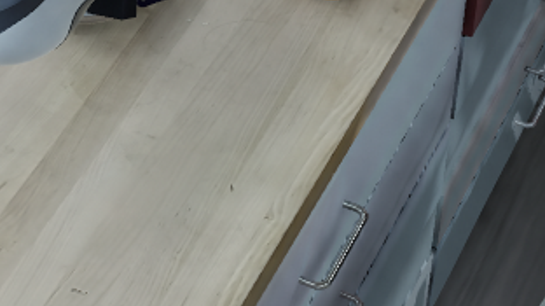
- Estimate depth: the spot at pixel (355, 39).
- The camera is 1.49 m from the spot at pixel (355, 39).
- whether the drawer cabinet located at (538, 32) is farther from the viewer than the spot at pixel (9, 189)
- yes
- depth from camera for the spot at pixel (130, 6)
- Depth: 1.17 m.
